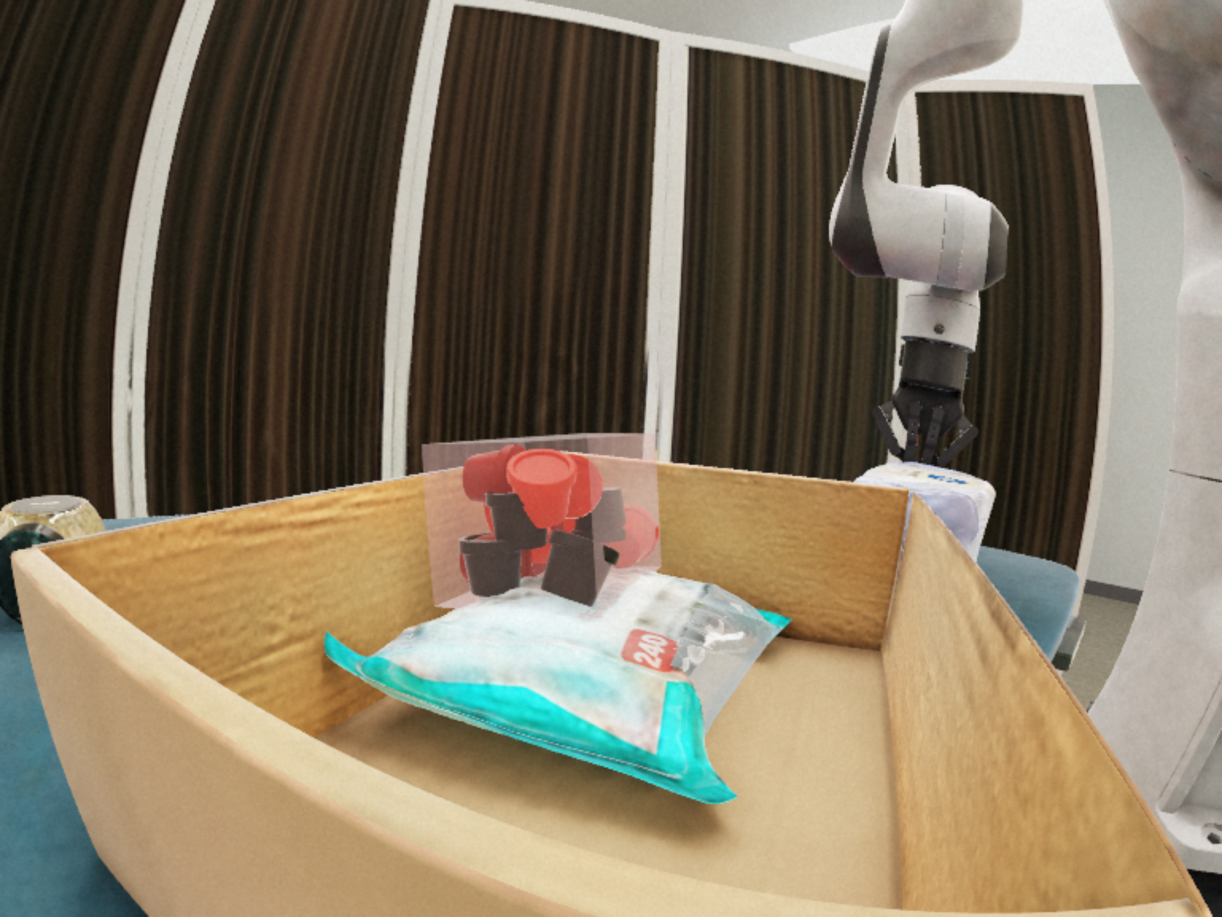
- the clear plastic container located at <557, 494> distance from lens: 254 mm
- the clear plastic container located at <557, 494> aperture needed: 76 mm
